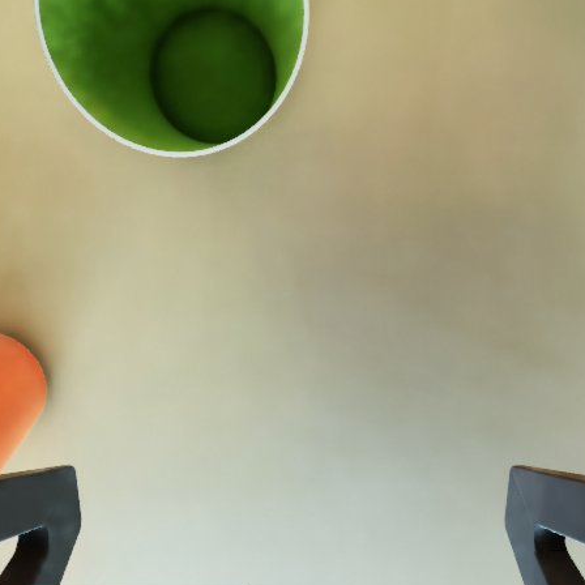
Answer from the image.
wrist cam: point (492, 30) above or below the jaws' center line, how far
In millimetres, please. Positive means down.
-128

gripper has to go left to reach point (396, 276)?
no

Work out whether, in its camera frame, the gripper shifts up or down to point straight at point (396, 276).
up

